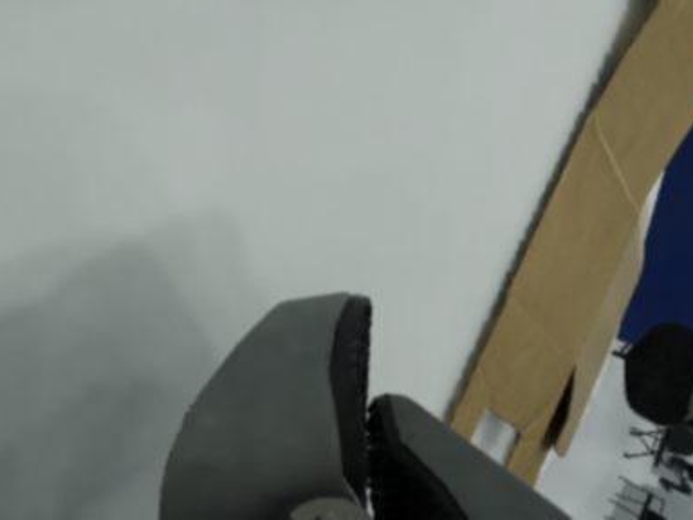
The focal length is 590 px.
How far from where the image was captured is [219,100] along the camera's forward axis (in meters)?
0.093

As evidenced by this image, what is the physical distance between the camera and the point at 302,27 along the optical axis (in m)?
0.103

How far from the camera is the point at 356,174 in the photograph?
0.128 m

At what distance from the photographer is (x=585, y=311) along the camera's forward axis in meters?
0.268

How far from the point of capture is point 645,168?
278mm

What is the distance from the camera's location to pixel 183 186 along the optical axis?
0.304 feet

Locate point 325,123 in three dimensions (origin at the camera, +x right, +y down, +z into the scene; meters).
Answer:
(-0.004, -0.026, 0.115)

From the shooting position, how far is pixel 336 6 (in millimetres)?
108

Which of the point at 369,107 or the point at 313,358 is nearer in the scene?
the point at 313,358

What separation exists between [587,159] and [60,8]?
0.698 feet

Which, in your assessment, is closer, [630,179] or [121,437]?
[121,437]

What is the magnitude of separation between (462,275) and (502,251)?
0.030 m

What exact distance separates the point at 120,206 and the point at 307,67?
43mm

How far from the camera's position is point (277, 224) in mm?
113

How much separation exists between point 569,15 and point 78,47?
0.172 metres

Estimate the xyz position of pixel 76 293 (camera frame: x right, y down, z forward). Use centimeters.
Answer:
(-3.8, 0.5, 8.3)

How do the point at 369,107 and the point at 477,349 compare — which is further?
the point at 477,349
